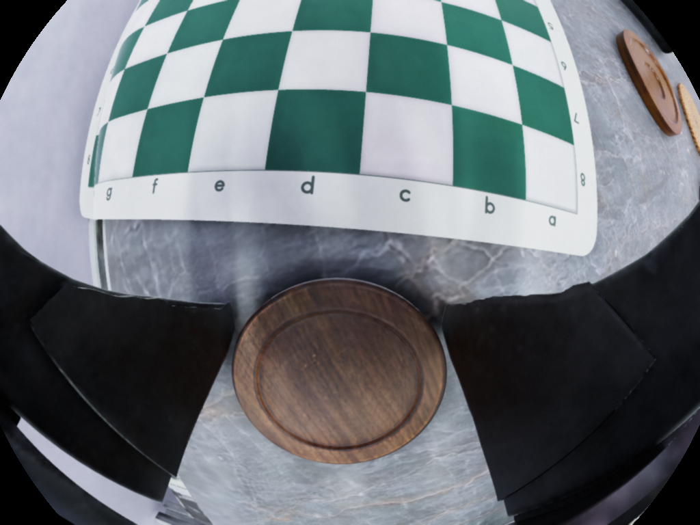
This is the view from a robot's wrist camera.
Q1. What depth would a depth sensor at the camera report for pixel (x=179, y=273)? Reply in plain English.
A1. Around 10.1 centimetres.

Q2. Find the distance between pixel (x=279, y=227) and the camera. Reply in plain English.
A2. Around 10.0 centimetres.

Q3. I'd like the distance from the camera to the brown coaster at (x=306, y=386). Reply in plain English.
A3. Estimated at 9.9 centimetres.

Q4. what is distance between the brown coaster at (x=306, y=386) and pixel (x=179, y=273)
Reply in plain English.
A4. The distance is about 7.4 centimetres.

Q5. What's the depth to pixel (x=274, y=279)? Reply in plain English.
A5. About 10.2 centimetres from the camera.

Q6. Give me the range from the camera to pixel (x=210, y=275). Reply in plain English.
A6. That's 10.1 centimetres.

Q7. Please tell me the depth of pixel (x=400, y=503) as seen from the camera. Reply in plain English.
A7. It's 11.4 centimetres away.

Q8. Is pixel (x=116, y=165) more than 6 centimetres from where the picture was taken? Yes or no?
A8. yes

